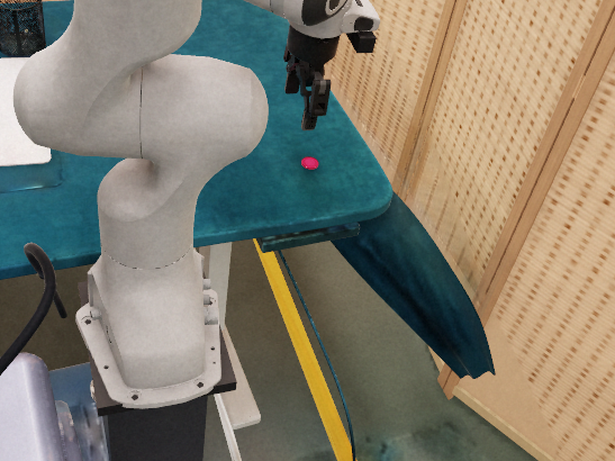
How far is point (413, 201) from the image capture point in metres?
2.00

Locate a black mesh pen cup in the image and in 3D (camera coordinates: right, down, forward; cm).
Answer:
(25, 48), at (-52.2, -33.6, 145.1)

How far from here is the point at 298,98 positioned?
1.46 meters

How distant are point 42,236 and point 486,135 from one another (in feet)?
3.04

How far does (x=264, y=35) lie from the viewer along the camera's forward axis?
1.60 metres

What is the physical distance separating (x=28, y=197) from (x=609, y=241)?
991 millimetres

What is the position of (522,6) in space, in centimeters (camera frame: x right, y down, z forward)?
(40.2, -42.0, 144.9)

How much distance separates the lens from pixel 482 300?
1.69 m

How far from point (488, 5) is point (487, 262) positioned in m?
0.53

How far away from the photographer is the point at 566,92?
4.366ft

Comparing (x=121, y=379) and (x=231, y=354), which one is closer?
(x=121, y=379)

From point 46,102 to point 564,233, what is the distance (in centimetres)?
102.0

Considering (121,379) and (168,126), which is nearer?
(168,126)

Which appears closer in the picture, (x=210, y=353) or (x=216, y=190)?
(x=210, y=353)

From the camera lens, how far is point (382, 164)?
2058mm

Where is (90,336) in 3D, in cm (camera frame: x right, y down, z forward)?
(-27.6, 13.5, 99.2)

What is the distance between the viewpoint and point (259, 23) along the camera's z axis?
5.371 ft

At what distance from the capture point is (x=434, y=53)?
1.76 metres
